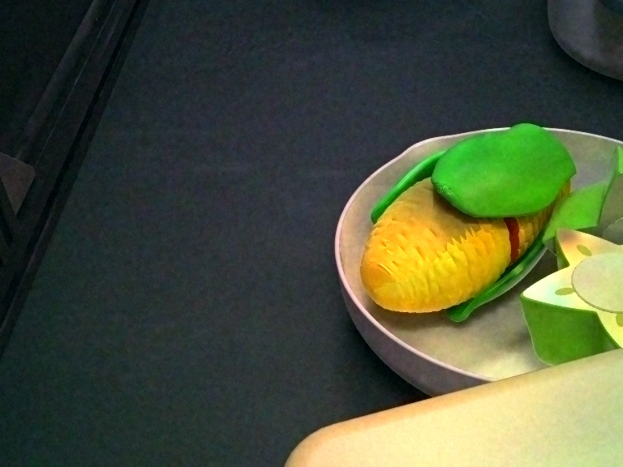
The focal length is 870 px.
<question>does the green vegetable at (x=516, y=176) exceed 15 cm in distance from the camera
Write 1 for yes and 0 for no.</question>
<answer>1</answer>
<question>is the point at (x=236, y=295) further away than 20 cm from cam
Write 1 for yes and 0 for no.</question>
<answer>1</answer>
<question>the point at (x=617, y=246) vs the point at (x=466, y=113), which is further away
Tell me briefly.</question>
<answer>My answer is the point at (x=466, y=113).</answer>
<question>Of the point at (x=509, y=229) and the point at (x=548, y=392), which sits deeper in the scene? Tell me briefly.</question>
<answer>The point at (x=509, y=229).</answer>
<question>What's the distance from my viewpoint to the point at (x=392, y=243)? Roughly is fine. Tell me briefly.</question>
<answer>25 cm or so.</answer>
<question>Using depth, how far is the green vegetable at (x=516, y=176) from the point at (x=392, y=243)? Roughly is fine. Tell me briefly.</question>
<answer>Looks like 4 cm.</answer>
